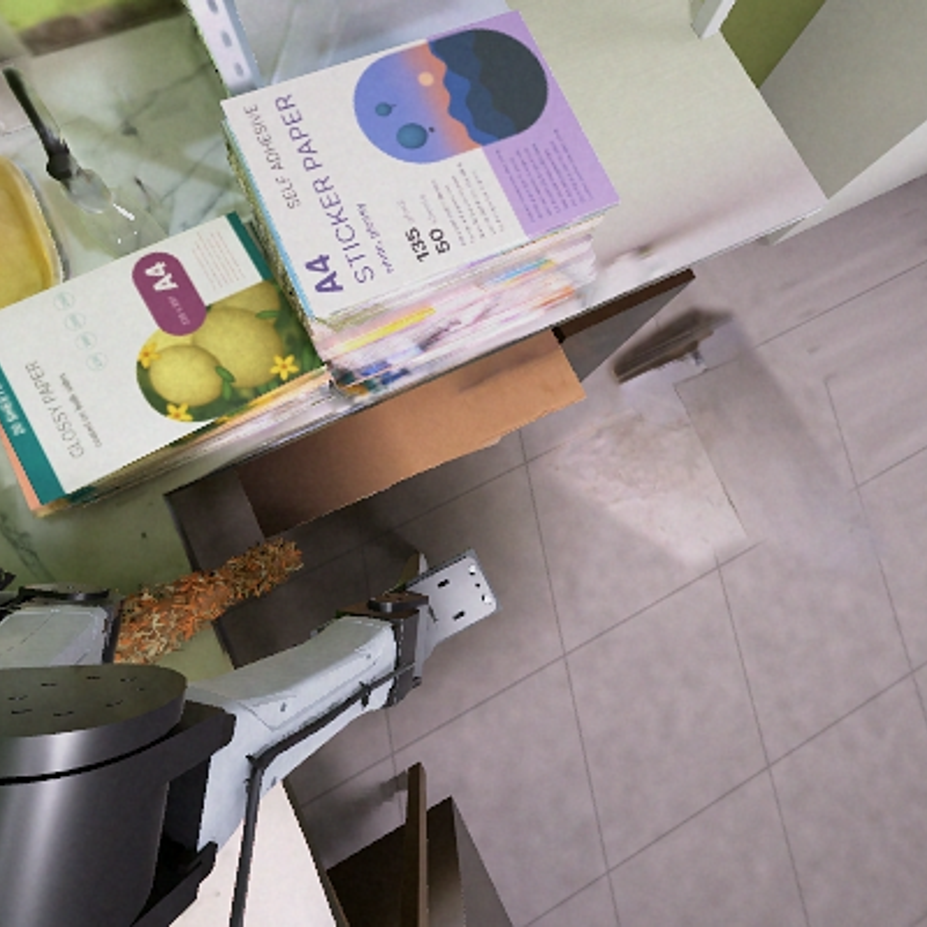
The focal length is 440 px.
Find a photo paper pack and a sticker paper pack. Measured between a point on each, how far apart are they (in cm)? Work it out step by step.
Photo paper pack: pixel (121, 337), depth ≈ 48.1 cm
Sticker paper pack: pixel (485, 302), depth ≈ 46.7 cm
Difference across the image ≈ 40.2 cm
Depth difference = 48.1 − 46.7 = 1.4 cm
Total distance = √(difference across the image² + depth difference²) = √(40.2² + 1.4²) = 40.2 cm
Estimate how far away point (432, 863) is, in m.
1.077
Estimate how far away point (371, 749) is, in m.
1.302
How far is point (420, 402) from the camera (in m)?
0.778
